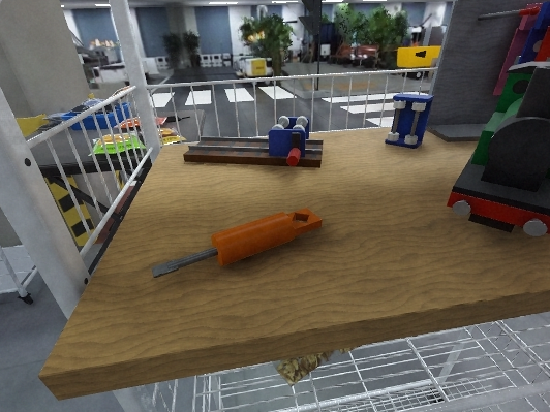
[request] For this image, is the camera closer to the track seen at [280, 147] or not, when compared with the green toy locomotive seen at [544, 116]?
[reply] No
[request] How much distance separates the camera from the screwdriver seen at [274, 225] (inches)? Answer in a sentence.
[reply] The camera is 6.6 inches from the screwdriver seen at [274, 225].
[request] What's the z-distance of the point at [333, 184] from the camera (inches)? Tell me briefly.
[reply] Around 9.9 inches.
